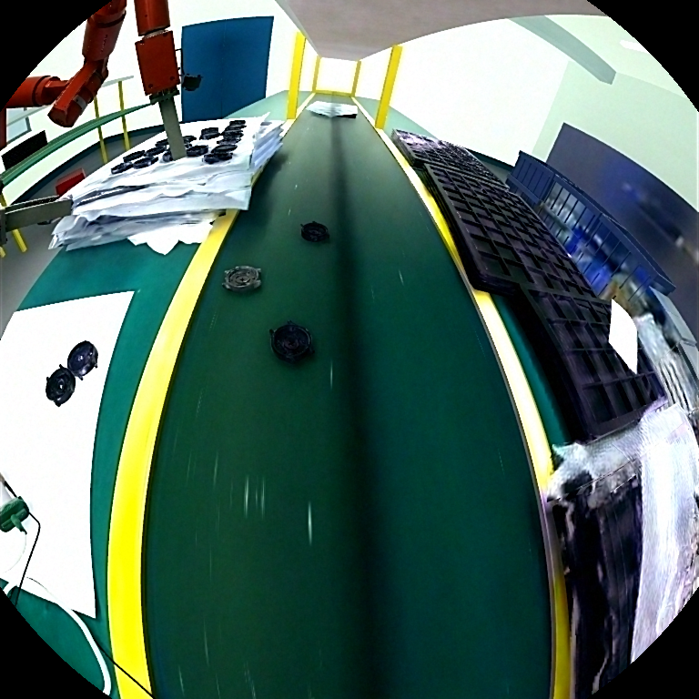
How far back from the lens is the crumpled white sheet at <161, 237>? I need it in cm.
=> 41.2
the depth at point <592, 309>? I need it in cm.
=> 44.8
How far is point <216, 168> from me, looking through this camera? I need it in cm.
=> 38.5
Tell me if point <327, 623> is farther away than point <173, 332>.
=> no
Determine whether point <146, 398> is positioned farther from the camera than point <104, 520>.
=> yes
